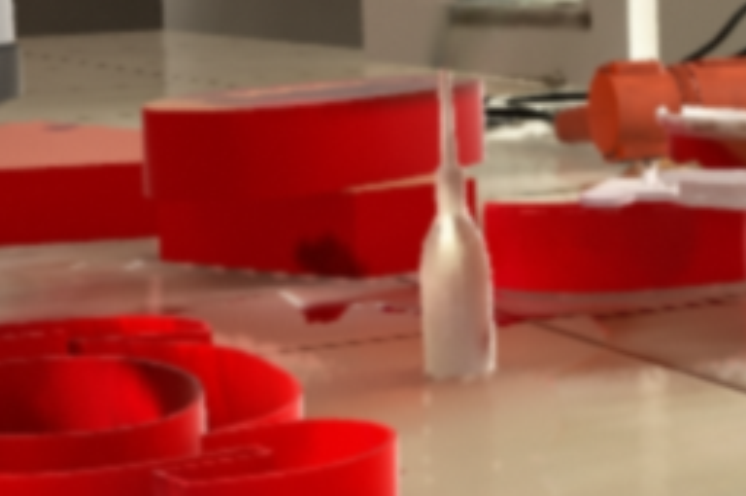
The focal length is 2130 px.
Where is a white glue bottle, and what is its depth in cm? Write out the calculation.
Pixel: (447, 275)
Opposite edges: (444, 70), (461, 375)
Size in the image = sqrt((461 - 444)^2 + (375 - 70)^2) = 305 px
Real size: about 12.4 cm
Depth = focal length * real size / size in the image = 2130 * 12.4 / 305 = 86.6 cm
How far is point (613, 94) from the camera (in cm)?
157.3
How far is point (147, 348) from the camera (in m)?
0.755
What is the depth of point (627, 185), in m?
1.117
